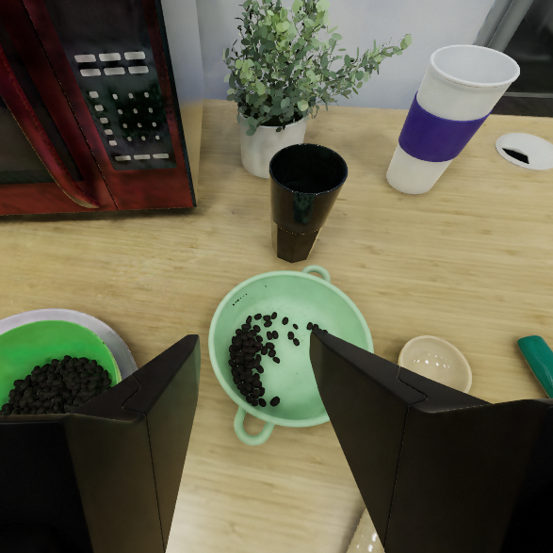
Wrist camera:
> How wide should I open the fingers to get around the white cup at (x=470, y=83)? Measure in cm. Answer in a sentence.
The real-world width of the white cup at (x=470, y=83) is close to 8.5 centimetres.
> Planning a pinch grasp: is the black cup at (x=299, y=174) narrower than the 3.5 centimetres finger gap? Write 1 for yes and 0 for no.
0
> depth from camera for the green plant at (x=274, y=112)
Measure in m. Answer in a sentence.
From the viewpoint of this photo, the green plant at (x=274, y=112) is 0.381 metres away.
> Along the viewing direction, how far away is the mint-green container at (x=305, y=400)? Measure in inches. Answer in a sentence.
From where the picture was taken, the mint-green container at (x=305, y=400) is about 12.6 inches away.
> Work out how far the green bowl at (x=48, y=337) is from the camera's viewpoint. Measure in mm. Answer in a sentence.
In camera coordinates, the green bowl at (x=48, y=337) has a depth of 321 millimetres.
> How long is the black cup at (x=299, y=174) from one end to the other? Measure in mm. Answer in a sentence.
Tip to tip, the black cup at (x=299, y=174) measures about 130 millimetres.
